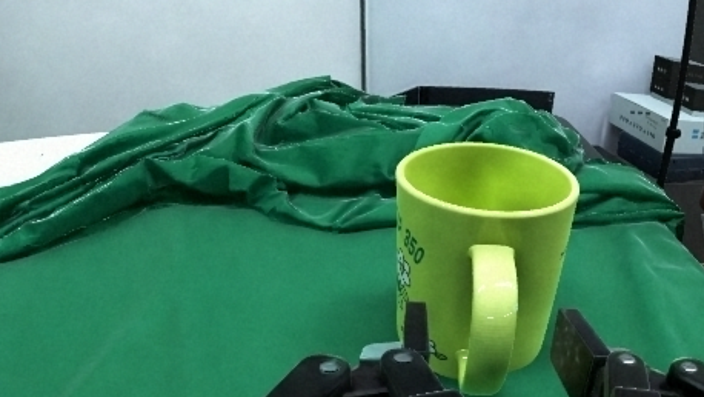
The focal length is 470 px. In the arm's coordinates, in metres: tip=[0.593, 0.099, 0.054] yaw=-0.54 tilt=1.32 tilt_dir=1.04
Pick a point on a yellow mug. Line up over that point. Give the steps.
Yellow mug: at (460, 254)
Where the gripper would land: (477, 391)
Offset right in the picture ≈ -0.009 m
Offset up in the picture ≈ 0.034 m
Picture right, in the arm's axes = (cos(yaw), sin(yaw)) = (cos(-0.54), sin(-0.54)) = (0.858, -0.514)
Picture up, in the arm's axes = (-sin(yaw), cos(yaw)) = (0.514, 0.858)
Move = offset right * picture right + offset up * picture up = -0.009 * (0.858, -0.514) + 0.034 * (0.514, 0.858) = (0.010, 0.034) m
New position = tip + move = (0.593, 0.099) + (0.010, 0.034) = (0.603, 0.133) m
Distance to move = sqrt(0.010^2 + 0.034^2) = 0.035 m
Already lined up (within 0.02 m)? 0.035 >= 0.02, so no
